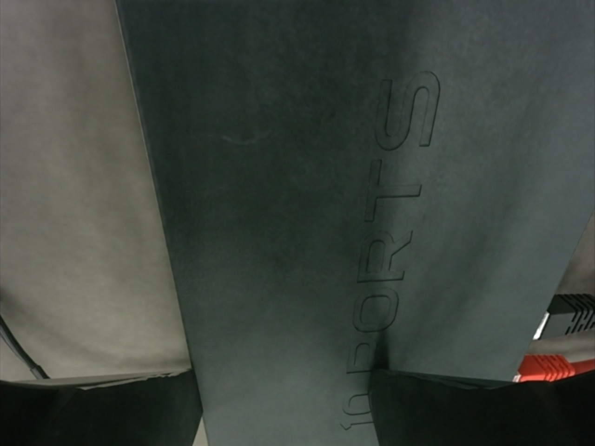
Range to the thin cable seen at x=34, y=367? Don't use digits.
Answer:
eleven centimetres
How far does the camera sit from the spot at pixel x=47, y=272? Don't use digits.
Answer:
ten centimetres
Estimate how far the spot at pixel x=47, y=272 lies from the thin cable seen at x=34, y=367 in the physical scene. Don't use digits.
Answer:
three centimetres
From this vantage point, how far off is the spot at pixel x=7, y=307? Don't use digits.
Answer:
eleven centimetres
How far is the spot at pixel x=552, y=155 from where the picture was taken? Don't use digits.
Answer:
seven centimetres
